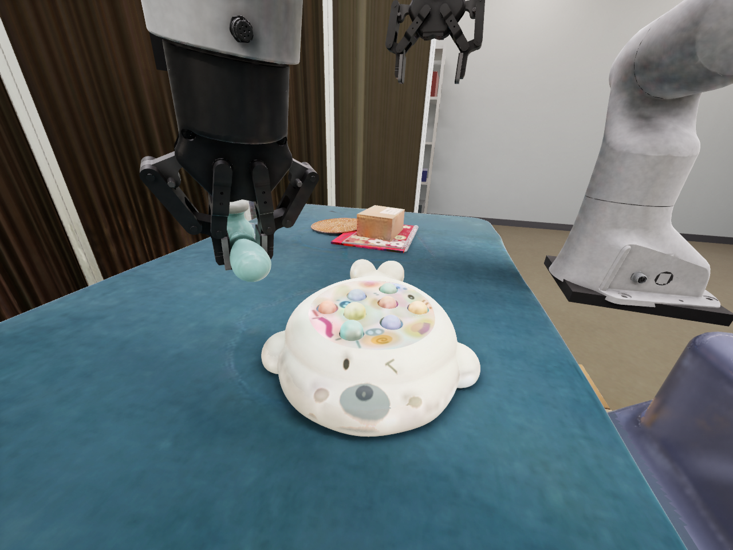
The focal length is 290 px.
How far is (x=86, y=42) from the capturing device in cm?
79.7

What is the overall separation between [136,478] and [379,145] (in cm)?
159.4

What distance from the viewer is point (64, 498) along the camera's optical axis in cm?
19.4

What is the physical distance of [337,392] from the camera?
0.24 meters

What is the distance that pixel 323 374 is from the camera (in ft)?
0.83

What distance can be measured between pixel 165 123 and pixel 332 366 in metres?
1.12

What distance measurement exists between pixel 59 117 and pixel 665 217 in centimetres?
139.8

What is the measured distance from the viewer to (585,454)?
233 mm

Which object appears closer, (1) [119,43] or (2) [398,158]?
(1) [119,43]

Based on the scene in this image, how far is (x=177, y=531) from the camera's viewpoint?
18.0 cm

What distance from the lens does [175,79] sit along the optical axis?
0.572 feet

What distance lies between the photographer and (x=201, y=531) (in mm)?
180

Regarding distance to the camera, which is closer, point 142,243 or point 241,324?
point 241,324

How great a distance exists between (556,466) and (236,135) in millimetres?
335

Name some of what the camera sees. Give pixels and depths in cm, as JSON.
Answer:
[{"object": "red spiral notebook", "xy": [355, 241], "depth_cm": 67.1}, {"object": "brown cardboard box", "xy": [387, 220], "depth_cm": 66.4}, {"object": "round brown woven coaster", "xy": [326, 225], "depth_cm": 79.9}]

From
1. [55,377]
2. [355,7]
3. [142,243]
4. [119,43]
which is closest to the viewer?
[55,377]

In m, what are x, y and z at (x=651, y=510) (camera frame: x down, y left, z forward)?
(0.162, -0.196, 0.198)

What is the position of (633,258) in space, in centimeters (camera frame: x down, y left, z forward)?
(-2.5, -39.8, 43.2)
